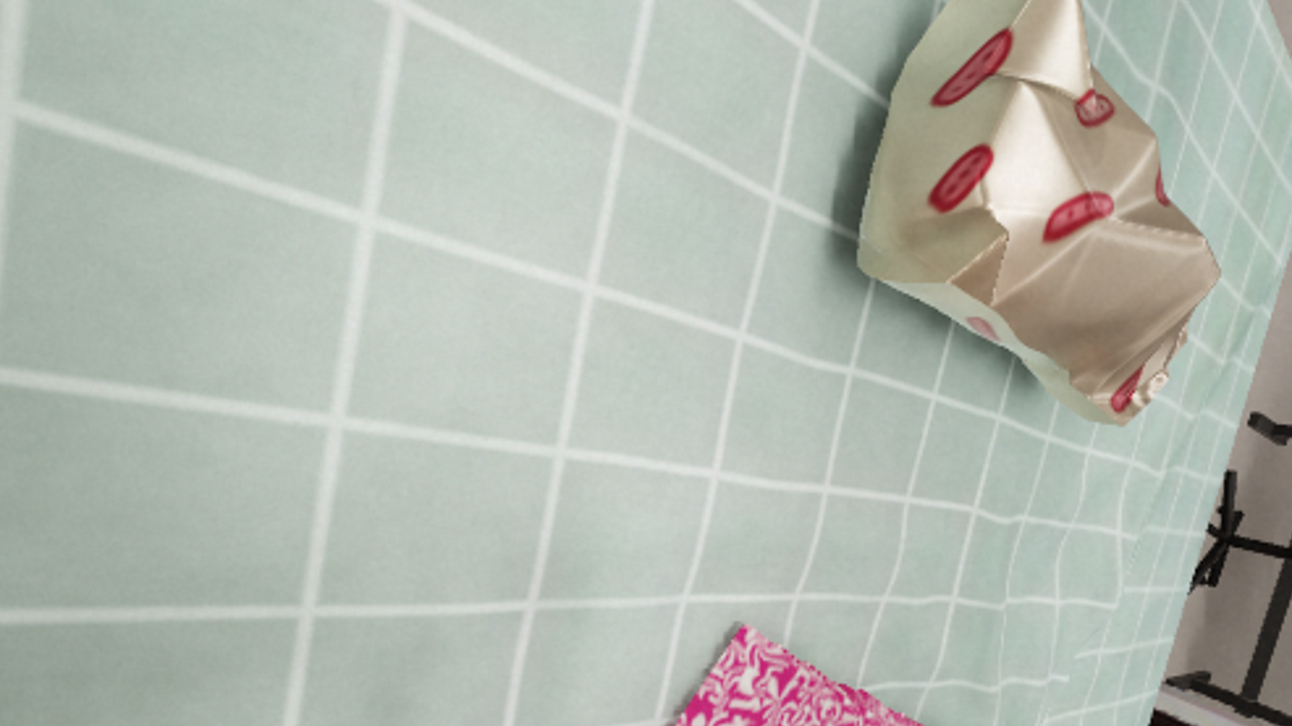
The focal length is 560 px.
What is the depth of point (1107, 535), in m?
0.303
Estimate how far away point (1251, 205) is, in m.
0.329
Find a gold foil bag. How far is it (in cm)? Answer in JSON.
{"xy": [984, 234], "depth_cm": 13.2}
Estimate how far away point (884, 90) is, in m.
0.167
